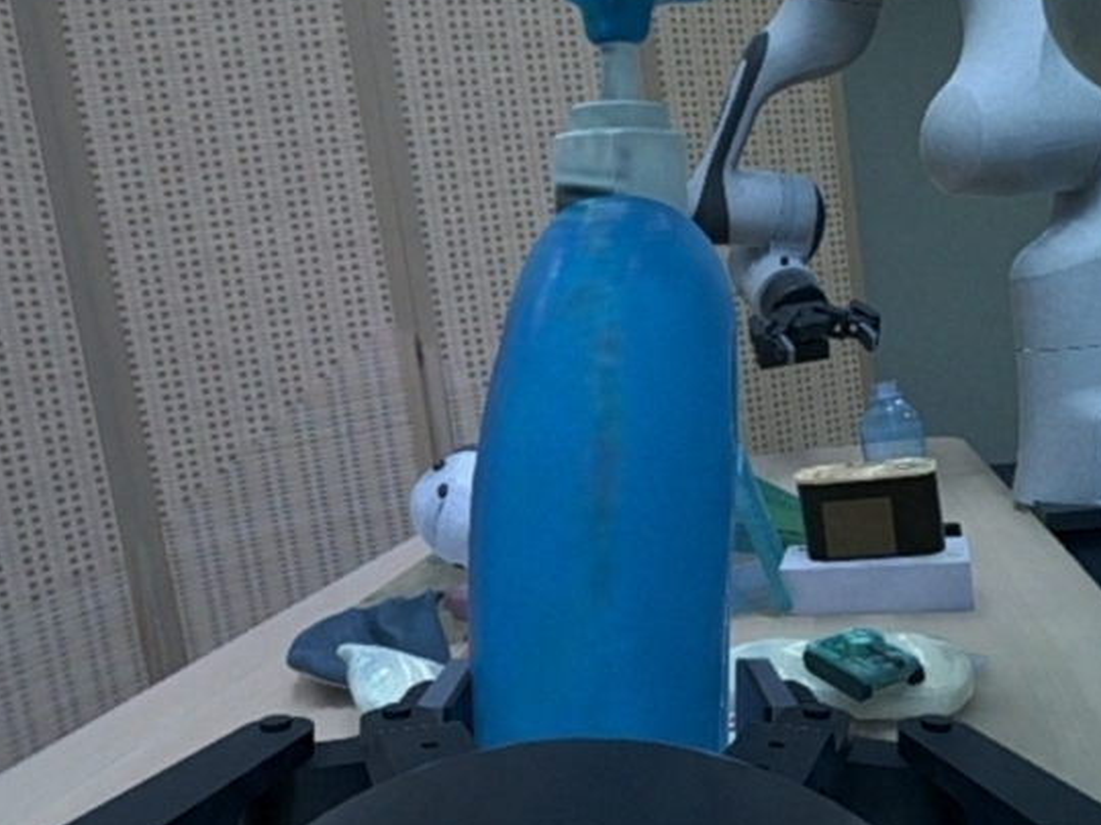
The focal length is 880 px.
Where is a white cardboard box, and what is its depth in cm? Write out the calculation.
Pixel: (907, 589)
Edges: (782, 579), (971, 574)
Apparent size = √((971 - 782)² + (579 - 574)²) = 189 px
Actual size ≈ 12.7 cm
Depth = focal length · actual size / apparent size = 880 · 12.7 / 189 = 59.1 cm
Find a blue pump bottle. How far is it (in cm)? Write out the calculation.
Pixel: (613, 276)
Edges: (474, 470), (737, 478)
Apparent size = √((737 - 474)² + (478 - 470)²) = 263 px
Actual size ≈ 5.1 cm
Depth = focal length · actual size / apparent size = 880 · 5.1 / 263 = 17.1 cm
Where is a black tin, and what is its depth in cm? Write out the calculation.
Pixel: (910, 495)
Edges: (800, 517), (941, 505)
Apparent size = √((941 - 800)² + (517 - 505)²) = 142 px
Actual size ≈ 9.6 cm
Depth = focal length · actual size / apparent size = 880 · 9.6 / 142 = 59.5 cm
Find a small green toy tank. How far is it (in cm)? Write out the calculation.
Pixel: (836, 656)
Edges: (817, 677), (902, 650)
Apparent size = √((902 - 817)² + (677 - 650)²) = 89 px
Actual size ≈ 4.9 cm
Depth = focal length · actual size / apparent size = 880 · 4.9 / 89 = 48.4 cm
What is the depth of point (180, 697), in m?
0.653
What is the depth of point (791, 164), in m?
1.756
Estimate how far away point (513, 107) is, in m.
1.535
